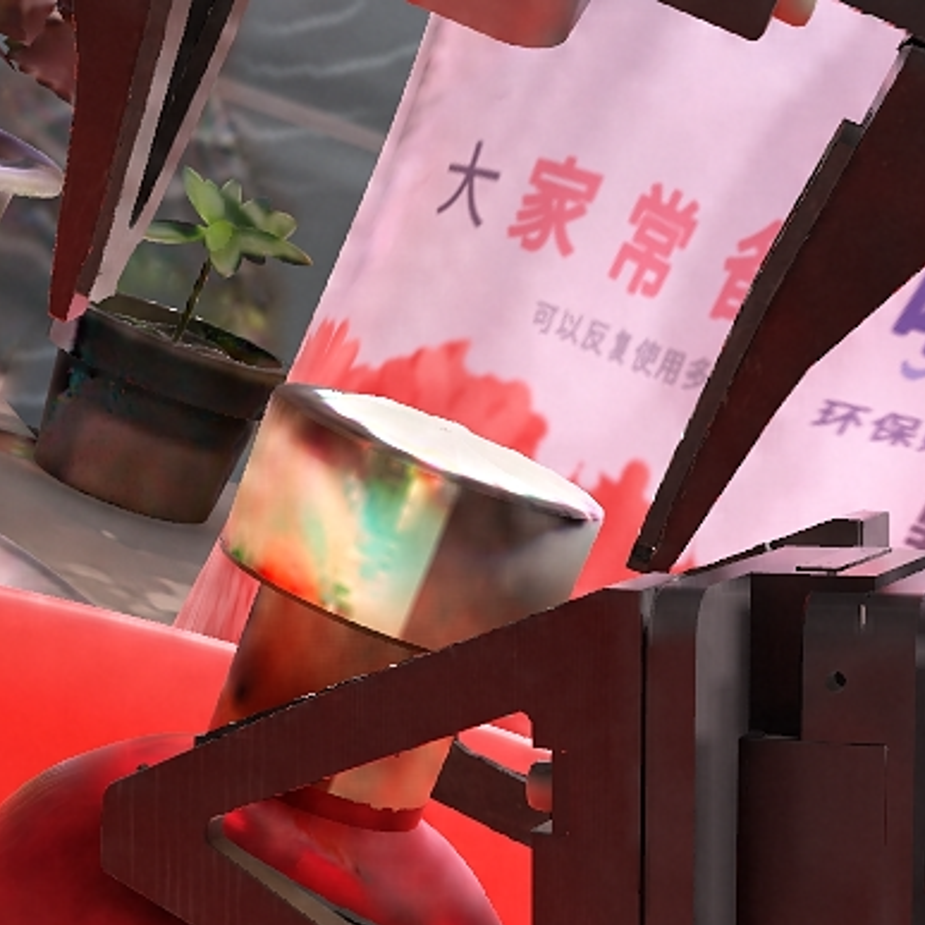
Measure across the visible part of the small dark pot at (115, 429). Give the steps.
Physical size ≈ 16.2 cm
Opposite edges: (86, 494), (254, 198)
Size in the image = sqrt((254 - 86)^2 + (494 - 198)^2) = 340 px
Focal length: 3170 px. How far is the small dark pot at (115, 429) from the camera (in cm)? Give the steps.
Distance = focal length * physical size / size in the image = 3170 * 16.2 / 340 = 151.0 cm
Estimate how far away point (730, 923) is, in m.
0.363
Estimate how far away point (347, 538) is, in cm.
39.7
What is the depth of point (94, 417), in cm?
150.8
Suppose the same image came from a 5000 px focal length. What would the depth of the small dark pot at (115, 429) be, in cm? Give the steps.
Distance = focal length * physical size / size in the image = 5000 * 16.2 / 340 = 238.2 cm
